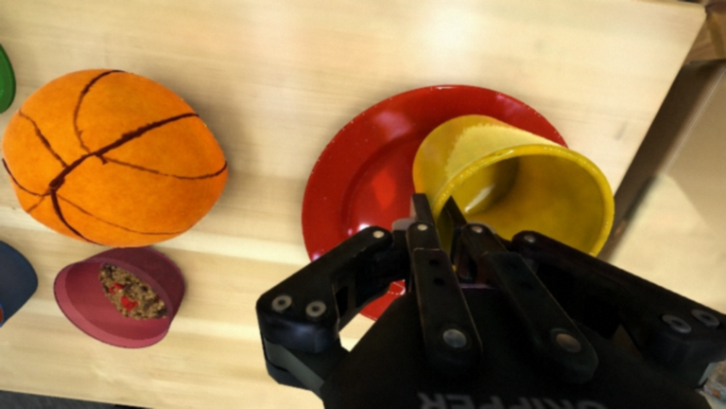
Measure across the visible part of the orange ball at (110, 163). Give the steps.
Real size ≈ 12.6 cm
Opposite edges: (63, 235), (163, 85)
Size in the image = √((163 − 63)² + (235 − 85)²) = 180 px
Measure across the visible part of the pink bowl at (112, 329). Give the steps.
Real size ≈ 11.7 cm
Opposite edges: (66, 266), (173, 318)
Size in the image = √((173 − 66)² + (318 − 266)²) = 119 px
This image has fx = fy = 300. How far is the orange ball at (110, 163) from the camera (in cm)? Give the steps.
Distance from the camera = focal length × real size ÷ size in the image = 300 × 12.6 ÷ 180 = 21.0 cm
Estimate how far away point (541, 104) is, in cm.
25.7
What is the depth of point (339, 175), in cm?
27.1
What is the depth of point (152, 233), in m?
0.226
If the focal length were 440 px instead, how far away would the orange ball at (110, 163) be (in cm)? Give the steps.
Distance from the camera = focal length × real size ÷ size in the image = 440 × 12.6 ÷ 180 = 30.8 cm
